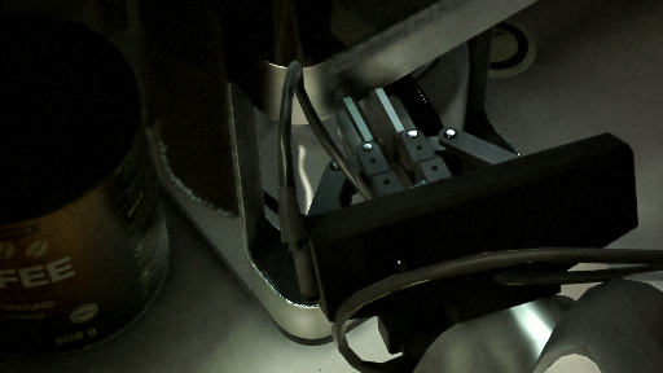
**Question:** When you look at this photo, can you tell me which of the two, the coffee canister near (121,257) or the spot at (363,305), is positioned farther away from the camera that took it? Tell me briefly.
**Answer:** The coffee canister near (121,257) lies farther out.

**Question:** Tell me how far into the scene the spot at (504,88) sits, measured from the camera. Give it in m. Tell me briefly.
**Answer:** The camera is 1.176 m from the spot at (504,88).

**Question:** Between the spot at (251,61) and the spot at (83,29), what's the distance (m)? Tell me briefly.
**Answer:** Looks like 0.201 m.

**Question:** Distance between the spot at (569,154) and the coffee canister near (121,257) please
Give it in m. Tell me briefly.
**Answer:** Just about 0.388 m.

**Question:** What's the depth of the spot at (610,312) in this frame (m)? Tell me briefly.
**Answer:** I'd say 0.424 m.

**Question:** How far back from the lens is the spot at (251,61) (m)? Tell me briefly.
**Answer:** It's 0.665 m away.

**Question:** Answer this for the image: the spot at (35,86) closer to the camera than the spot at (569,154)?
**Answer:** No.

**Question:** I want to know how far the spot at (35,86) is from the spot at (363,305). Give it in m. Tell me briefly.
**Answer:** They're about 0.382 m apart.

